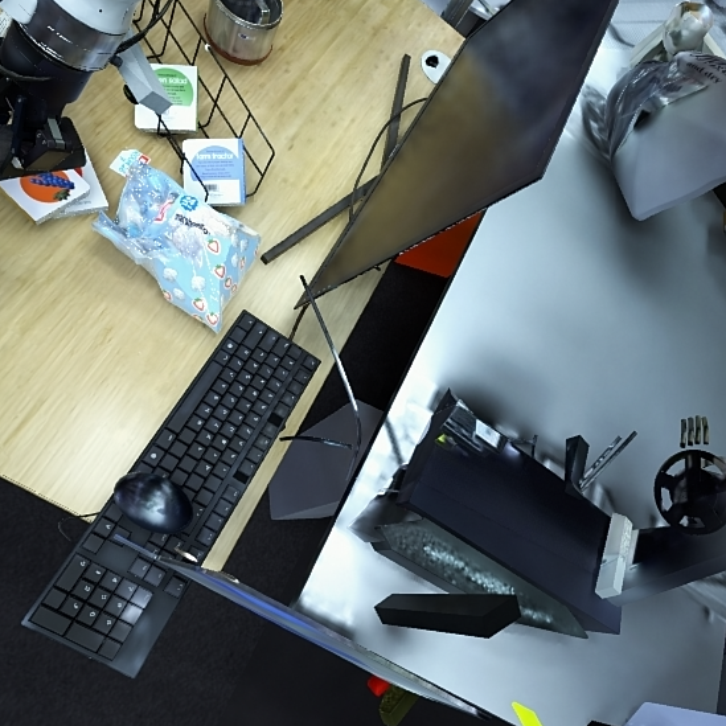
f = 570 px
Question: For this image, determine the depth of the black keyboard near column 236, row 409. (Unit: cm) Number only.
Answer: 74.5

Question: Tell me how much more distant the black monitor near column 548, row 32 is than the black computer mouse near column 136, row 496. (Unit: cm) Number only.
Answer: 11.0

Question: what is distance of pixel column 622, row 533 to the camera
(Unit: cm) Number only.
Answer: 77.9

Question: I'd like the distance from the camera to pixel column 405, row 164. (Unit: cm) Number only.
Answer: 87.5

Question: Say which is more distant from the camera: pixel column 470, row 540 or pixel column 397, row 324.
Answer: pixel column 397, row 324

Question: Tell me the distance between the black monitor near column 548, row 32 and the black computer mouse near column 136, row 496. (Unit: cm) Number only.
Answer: 76.0

